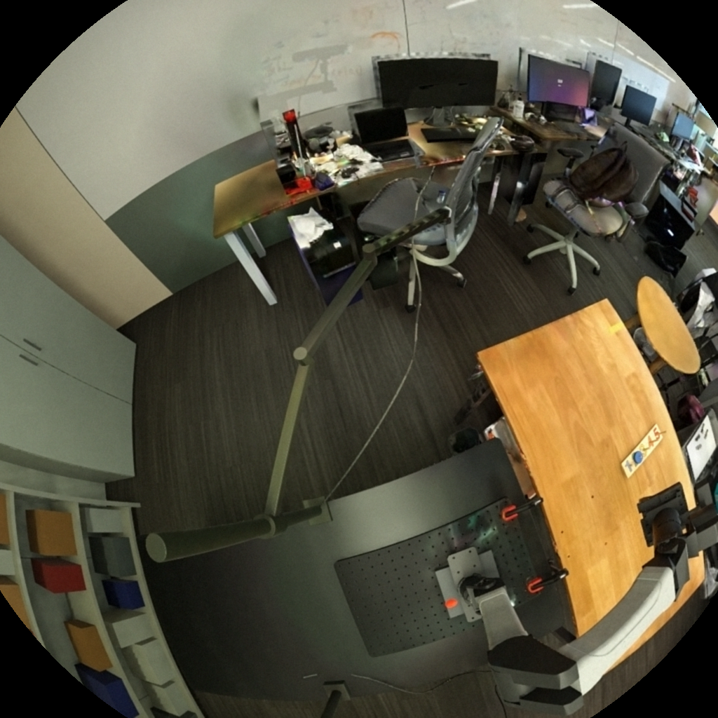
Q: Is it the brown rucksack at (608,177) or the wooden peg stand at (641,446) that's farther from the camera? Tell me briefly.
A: The brown rucksack is the more distant one.
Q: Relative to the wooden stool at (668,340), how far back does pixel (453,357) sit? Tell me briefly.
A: 0.963 m behind.
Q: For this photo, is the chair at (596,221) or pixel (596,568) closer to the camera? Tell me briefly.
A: pixel (596,568)
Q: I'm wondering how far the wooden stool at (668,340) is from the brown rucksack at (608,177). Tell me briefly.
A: ~1.016 m
